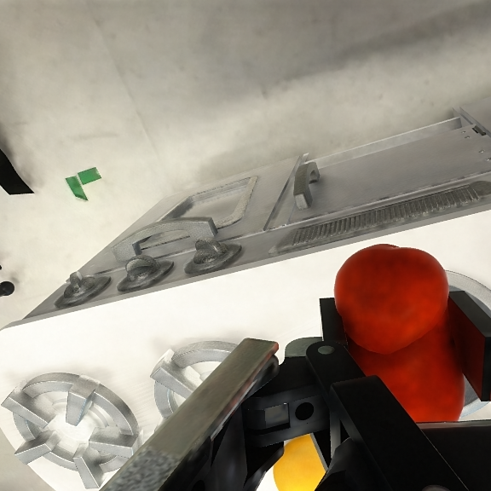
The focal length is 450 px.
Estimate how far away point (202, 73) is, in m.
0.743
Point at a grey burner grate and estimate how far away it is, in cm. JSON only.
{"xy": [106, 429], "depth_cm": 46.4}
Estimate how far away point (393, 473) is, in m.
0.075
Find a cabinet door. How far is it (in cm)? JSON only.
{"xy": [427, 172], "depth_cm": 45.5}
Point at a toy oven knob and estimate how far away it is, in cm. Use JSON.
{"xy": [83, 285], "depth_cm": 46.0}
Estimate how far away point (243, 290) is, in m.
0.379
